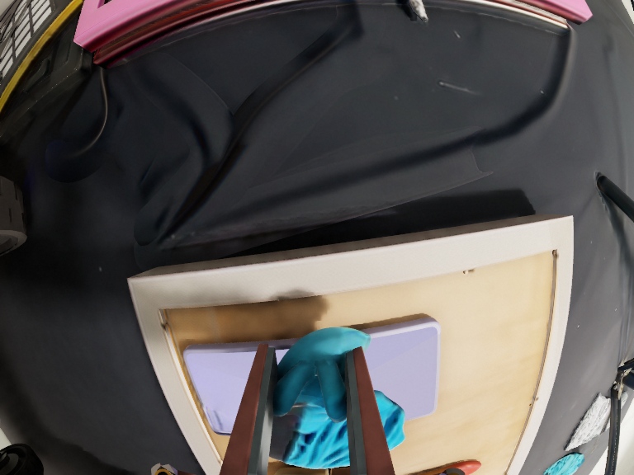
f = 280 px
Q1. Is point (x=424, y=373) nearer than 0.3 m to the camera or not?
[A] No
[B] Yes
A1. B

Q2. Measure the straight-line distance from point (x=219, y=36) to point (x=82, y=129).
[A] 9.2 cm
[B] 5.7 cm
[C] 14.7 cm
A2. C

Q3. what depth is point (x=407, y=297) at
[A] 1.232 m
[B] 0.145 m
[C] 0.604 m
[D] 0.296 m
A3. B

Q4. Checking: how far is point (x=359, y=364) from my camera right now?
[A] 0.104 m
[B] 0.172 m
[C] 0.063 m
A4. A

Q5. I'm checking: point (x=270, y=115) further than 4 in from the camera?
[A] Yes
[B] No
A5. A

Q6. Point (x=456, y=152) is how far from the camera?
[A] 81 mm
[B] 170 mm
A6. B

